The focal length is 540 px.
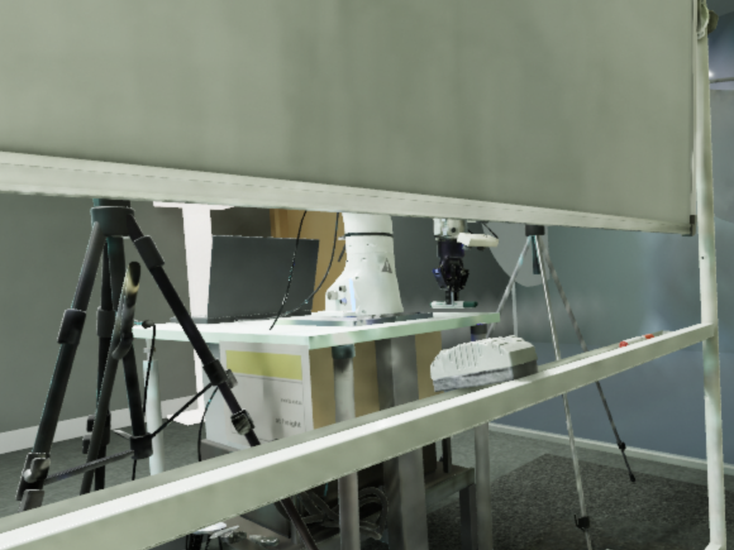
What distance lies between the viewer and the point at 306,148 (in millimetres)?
461

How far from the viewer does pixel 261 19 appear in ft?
1.437

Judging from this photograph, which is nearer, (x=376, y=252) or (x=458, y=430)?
(x=458, y=430)

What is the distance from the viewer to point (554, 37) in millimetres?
689

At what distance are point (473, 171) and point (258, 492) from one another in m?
0.383

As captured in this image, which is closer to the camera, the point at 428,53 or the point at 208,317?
the point at 428,53

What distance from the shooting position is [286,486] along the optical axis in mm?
405

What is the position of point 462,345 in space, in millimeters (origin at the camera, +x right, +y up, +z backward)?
(126, -91, -670)

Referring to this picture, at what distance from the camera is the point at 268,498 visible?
396 mm

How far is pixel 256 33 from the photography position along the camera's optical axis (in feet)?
1.428

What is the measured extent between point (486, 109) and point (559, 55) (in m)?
0.186

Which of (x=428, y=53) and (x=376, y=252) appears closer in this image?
(x=428, y=53)

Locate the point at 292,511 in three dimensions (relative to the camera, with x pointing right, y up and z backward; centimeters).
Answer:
(-12.4, -43.6, -101.2)

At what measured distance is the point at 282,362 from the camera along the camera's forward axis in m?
1.043

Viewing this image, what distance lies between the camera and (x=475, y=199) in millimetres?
590

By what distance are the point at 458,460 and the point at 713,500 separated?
1.384 metres

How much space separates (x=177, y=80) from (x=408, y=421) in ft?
1.041
